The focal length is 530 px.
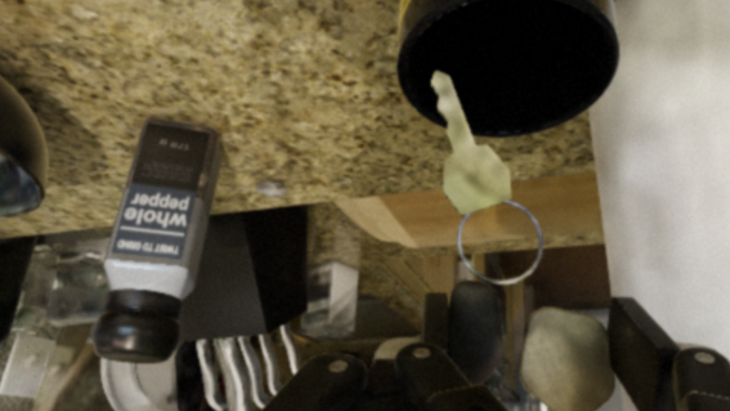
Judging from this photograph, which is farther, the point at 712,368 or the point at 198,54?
the point at 198,54

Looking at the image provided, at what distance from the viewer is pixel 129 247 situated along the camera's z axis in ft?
1.24

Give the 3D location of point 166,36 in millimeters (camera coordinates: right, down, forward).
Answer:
(-117, -101, 345)

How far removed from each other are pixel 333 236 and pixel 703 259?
29.64 inches

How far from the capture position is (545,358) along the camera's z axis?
0.511 ft

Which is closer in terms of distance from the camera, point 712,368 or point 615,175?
point 712,368

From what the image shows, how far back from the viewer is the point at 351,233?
903 mm

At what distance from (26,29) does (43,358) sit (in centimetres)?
91.3

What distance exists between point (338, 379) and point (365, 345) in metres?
1.73

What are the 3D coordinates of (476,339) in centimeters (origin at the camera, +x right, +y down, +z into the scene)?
(3.5, 4.2, 15.7)

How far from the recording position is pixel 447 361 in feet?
0.37

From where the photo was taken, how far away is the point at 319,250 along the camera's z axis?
3.232ft

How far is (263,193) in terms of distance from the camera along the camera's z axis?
51.7 centimetres

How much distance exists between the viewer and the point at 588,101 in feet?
0.68

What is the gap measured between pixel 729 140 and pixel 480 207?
0.385ft

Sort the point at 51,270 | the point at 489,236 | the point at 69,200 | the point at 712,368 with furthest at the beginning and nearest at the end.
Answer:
the point at 51,270 > the point at 489,236 > the point at 69,200 > the point at 712,368

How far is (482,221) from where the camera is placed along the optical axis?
74.2 cm

